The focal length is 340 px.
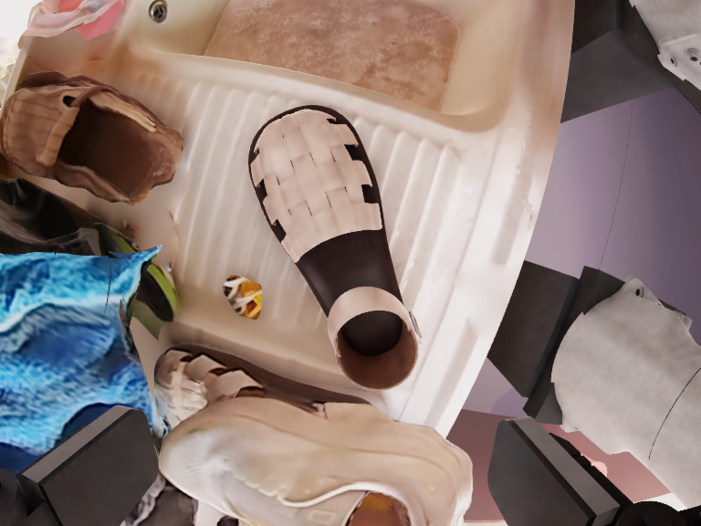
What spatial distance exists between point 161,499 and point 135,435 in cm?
23.0

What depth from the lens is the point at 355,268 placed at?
28.0cm

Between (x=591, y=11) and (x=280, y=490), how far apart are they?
2.086 feet

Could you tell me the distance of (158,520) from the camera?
18.9 centimetres

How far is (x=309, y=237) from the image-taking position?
9.06 inches

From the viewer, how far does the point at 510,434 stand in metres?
0.060

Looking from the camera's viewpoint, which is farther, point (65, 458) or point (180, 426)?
point (180, 426)

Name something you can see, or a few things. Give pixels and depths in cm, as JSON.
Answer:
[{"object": "white woven sandal", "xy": [296, 195], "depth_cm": 23.1}, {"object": "brown slipper", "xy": [109, 160], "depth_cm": 22.4}]

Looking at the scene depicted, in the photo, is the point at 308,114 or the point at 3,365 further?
the point at 308,114

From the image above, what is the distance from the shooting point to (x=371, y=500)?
222mm

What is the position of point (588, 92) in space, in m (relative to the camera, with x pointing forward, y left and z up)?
(0.421, -0.406, 0.290)

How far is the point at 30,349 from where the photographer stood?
0.331ft

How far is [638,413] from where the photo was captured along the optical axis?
173 millimetres

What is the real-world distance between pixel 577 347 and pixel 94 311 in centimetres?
37.9

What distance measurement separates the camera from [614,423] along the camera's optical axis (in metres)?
0.198

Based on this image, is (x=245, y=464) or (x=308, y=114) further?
(x=308, y=114)

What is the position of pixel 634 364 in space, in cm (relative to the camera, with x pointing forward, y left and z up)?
(19.6, -23.1, -8.3)

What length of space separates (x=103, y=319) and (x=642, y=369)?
0.384 metres
